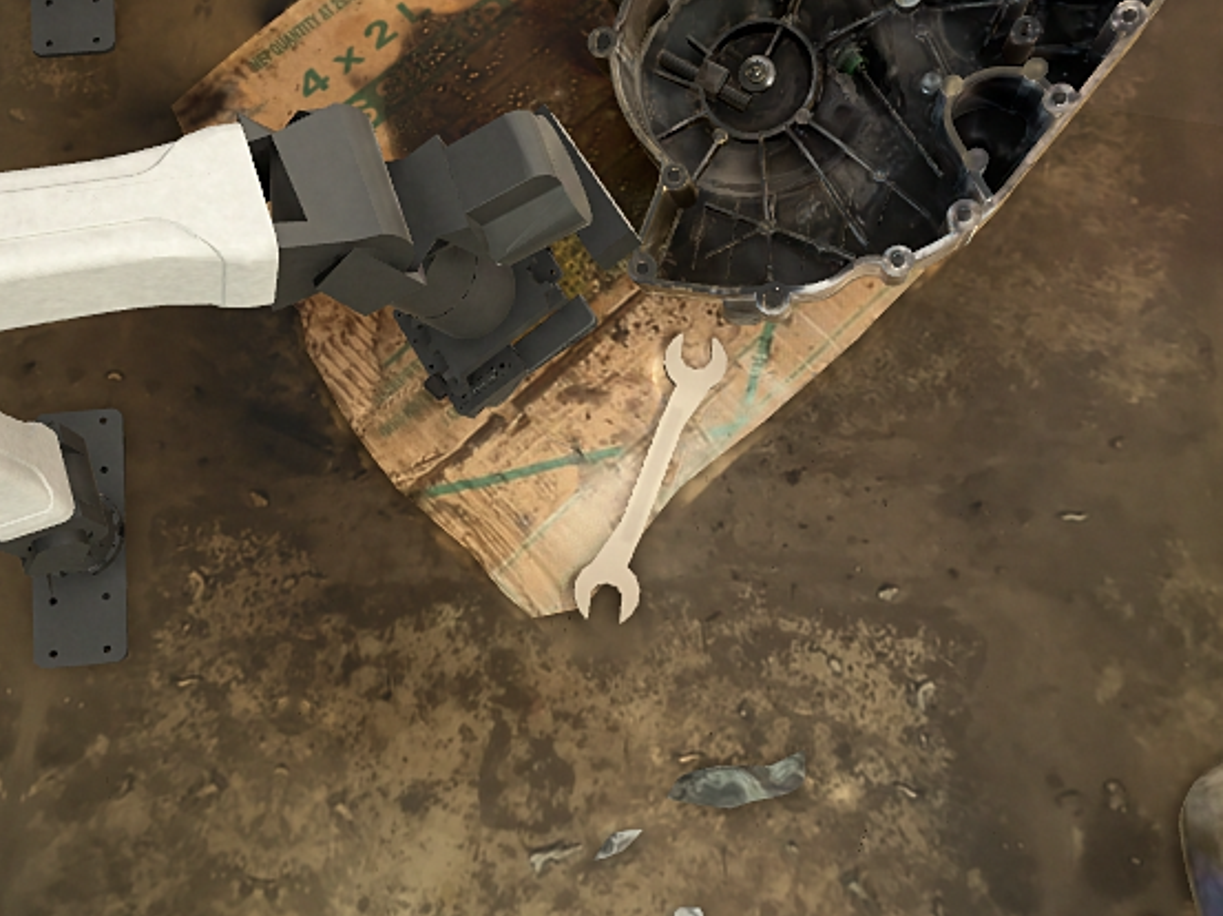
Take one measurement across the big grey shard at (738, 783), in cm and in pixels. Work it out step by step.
Actual size ≈ 10.5 cm
Opposite edges: (666, 796), (804, 772)
Apparent size = √((804 − 666)² + (796 − 772)²) = 140 px
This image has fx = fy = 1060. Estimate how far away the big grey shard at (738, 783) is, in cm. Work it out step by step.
Depth = focal length × actual size ÷ apparent size = 1060 × 10.5 ÷ 140 = 79.5 cm
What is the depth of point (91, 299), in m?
0.447
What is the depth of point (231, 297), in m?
0.469
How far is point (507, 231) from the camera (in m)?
0.514
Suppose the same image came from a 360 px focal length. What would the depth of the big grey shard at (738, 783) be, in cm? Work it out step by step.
Depth = focal length × actual size ÷ apparent size = 360 × 10.5 ÷ 140 = 27.0 cm
